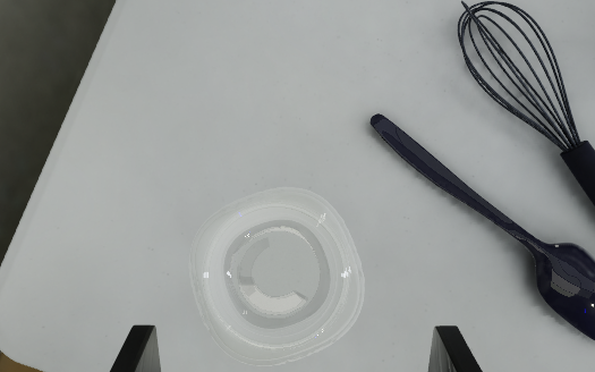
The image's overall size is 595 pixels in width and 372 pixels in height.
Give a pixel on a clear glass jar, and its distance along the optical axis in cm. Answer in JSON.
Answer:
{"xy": [270, 271], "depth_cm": 33.8}

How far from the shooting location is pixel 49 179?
34.9 centimetres

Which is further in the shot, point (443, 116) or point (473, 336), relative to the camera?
point (443, 116)

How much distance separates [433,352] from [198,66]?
30.9 cm

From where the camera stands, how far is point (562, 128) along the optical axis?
1.186ft

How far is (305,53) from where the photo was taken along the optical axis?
380 millimetres

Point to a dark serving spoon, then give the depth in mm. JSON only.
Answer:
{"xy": [576, 287], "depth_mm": 324}

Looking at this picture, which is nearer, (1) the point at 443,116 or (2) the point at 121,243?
(2) the point at 121,243

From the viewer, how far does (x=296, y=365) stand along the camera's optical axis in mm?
331

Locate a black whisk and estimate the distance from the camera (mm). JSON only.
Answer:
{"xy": [592, 168], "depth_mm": 342}

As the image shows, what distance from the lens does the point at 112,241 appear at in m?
0.342

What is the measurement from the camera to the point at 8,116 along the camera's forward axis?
582 millimetres

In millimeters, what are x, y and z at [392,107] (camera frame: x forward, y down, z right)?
(374, -67, 80)

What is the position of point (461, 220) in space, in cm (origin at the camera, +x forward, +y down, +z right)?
(35.8, 2.8, 13.2)

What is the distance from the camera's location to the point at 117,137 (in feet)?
1.176

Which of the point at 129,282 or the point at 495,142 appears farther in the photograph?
the point at 495,142

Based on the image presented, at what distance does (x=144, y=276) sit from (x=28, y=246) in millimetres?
95

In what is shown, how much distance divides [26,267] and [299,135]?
24.0 centimetres

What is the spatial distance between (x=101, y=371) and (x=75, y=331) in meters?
0.036

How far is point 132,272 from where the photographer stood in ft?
1.109
